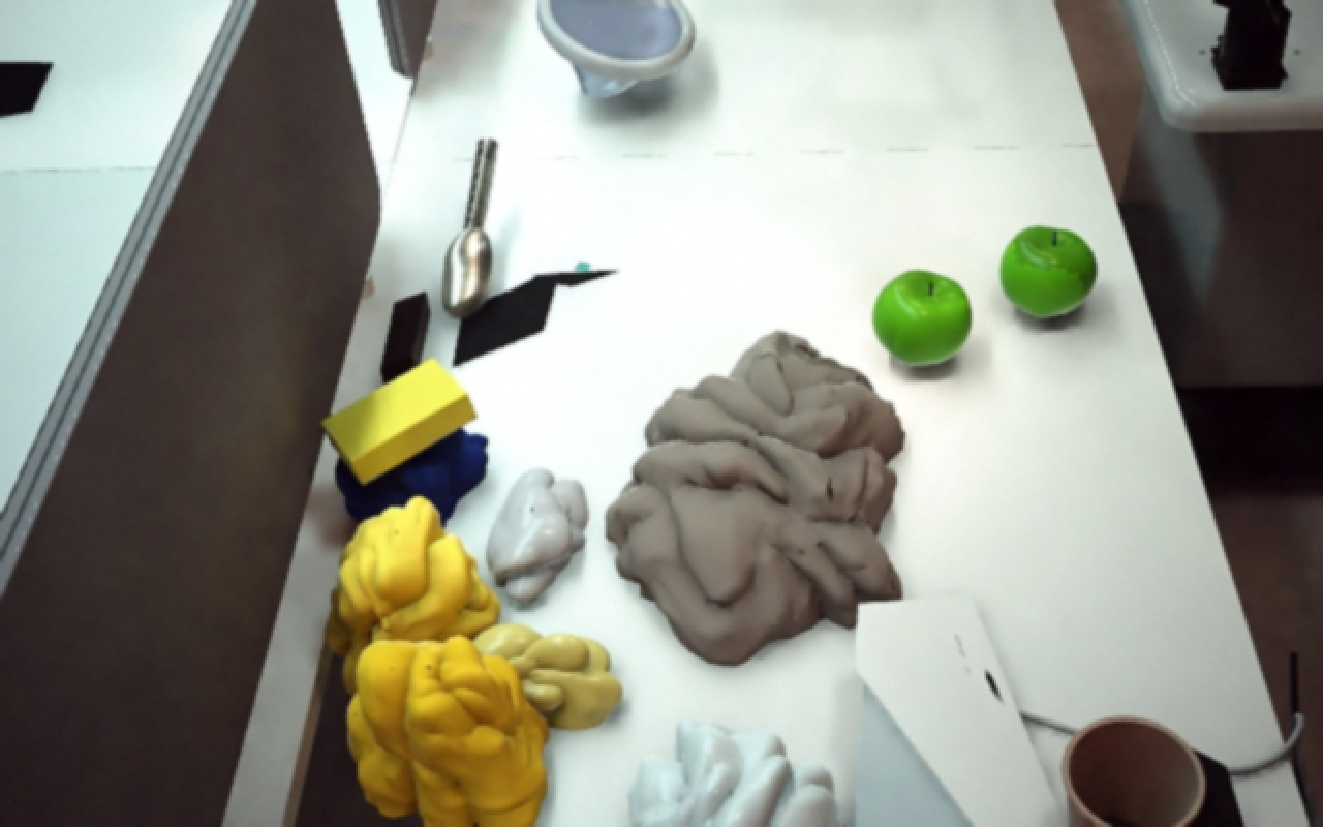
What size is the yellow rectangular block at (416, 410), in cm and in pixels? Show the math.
Physical size: about 10.3 cm
Endpoints: (339, 455), (460, 385)
Size in the image = sqrt((460 - 339)^2 + (455 - 385)^2) = 140 px
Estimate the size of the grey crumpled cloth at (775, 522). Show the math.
Physical size: about 21.8 cm
Endpoints: (693, 386), (836, 623)
Size in the image = sqrt((836 - 693)^2 + (623 - 386)^2) = 277 px
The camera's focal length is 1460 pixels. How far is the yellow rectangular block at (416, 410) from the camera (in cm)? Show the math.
Distance from the camera = focal length * physical size / size in the image = 1460 * 10.3 / 140 = 107.4 cm
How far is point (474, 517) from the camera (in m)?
1.13
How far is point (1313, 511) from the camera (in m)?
2.06
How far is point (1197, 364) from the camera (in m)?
1.93
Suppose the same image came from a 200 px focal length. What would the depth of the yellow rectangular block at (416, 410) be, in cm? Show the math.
Distance from the camera = focal length * physical size / size in the image = 200 * 10.3 / 140 = 14.7 cm
